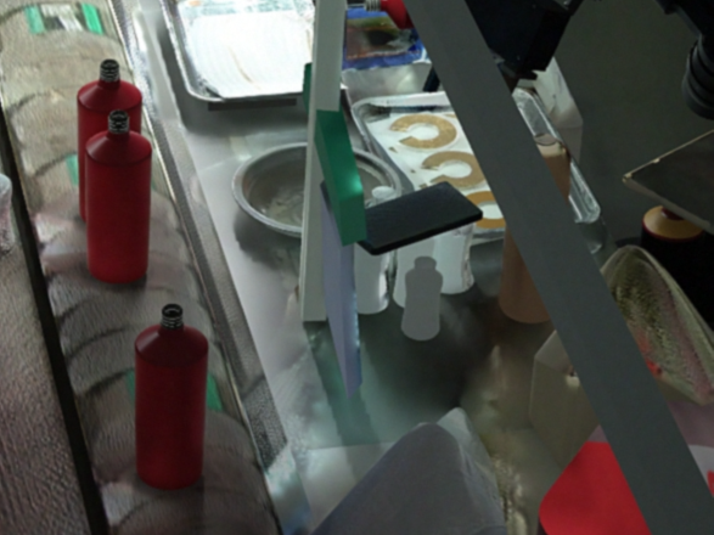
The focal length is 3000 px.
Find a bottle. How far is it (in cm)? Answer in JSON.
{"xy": [128, 158], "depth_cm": 344.8}
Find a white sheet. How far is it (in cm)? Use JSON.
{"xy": [241, 49], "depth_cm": 395.7}
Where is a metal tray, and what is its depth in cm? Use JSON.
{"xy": [236, 1], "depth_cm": 407.0}
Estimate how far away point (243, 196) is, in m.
3.66
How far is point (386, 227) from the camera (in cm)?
346.4
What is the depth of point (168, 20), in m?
4.00
